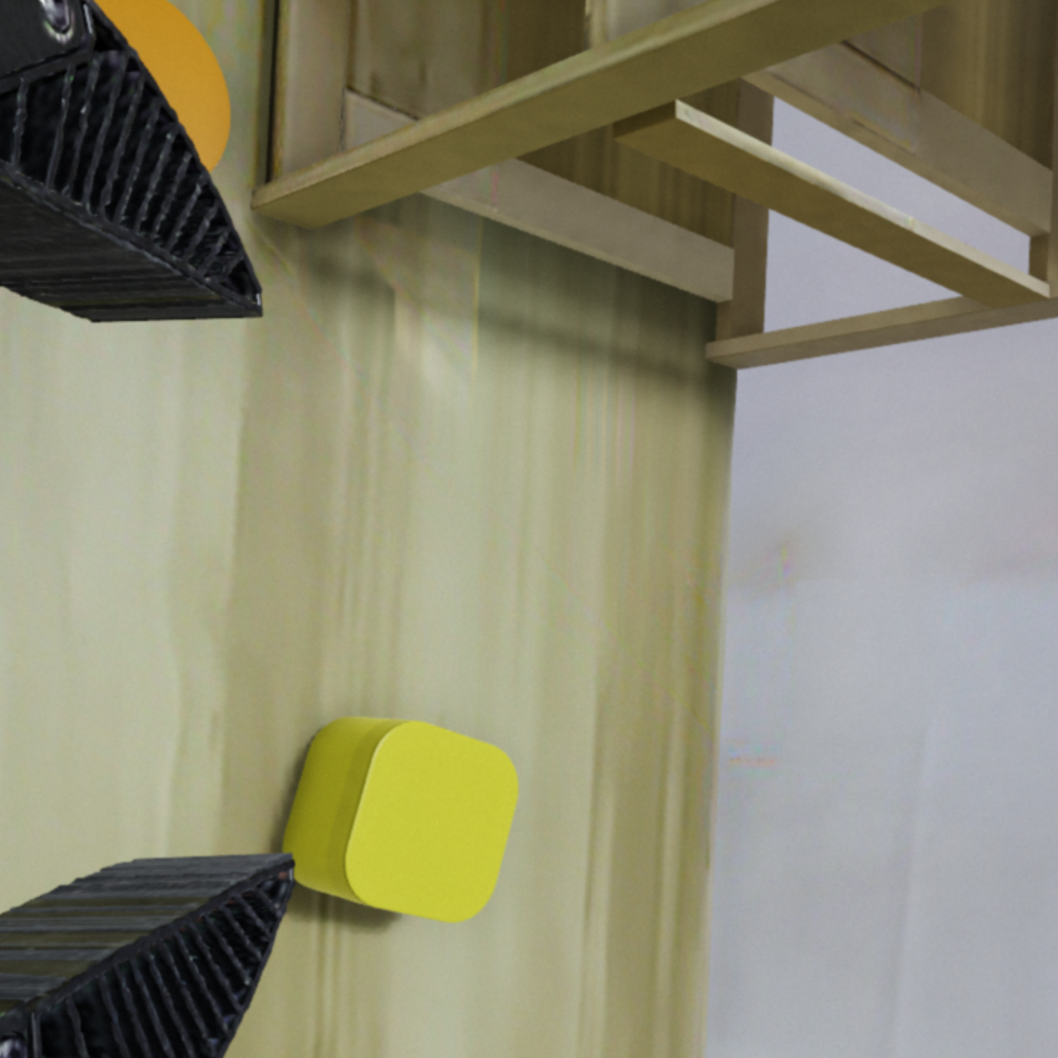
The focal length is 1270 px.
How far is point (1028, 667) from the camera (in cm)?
44.0
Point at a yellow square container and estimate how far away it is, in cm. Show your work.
Pixel: (303, 838)
Edges: (311, 887), (350, 717)
Size in the image = √((350 − 311)² + (887 − 717)²) = 174 px
Physical size ≈ 5.2 cm
Distance = focal length × physical size / size in the image = 1270 × 5.2 / 174 = 38.0 cm
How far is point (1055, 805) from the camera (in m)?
0.429
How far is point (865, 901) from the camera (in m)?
0.486
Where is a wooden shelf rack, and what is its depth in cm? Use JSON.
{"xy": [924, 65], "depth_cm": 36.9}
